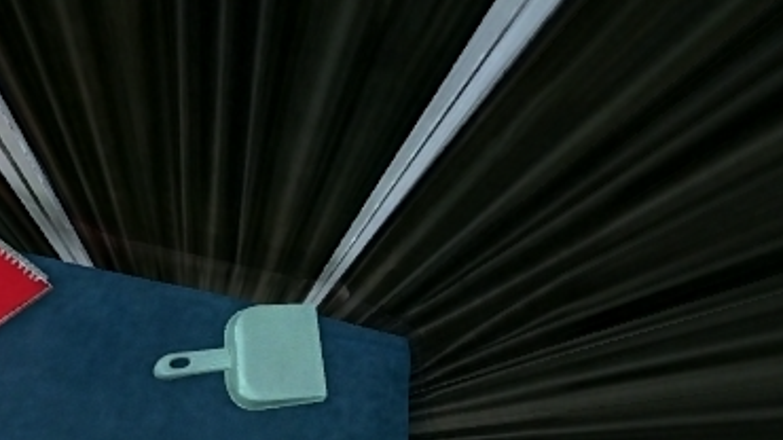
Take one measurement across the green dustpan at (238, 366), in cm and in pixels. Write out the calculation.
True size ≈ 11.7 cm
Endpoints: (232, 317), (244, 408)
Apparent size = sqrt((244 - 232)^2 + (408 - 317)^2) = 92 px
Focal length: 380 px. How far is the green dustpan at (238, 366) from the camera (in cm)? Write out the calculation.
Depth = focal length * true size / apparent size = 380 * 11.7 / 92 = 48.3 cm
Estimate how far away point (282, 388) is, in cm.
49.0
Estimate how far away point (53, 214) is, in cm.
60.6
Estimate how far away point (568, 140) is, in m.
0.361
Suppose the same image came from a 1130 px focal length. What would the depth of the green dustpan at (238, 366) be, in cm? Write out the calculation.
Depth = focal length * true size / apparent size = 1130 * 11.7 / 92 = 143.7 cm
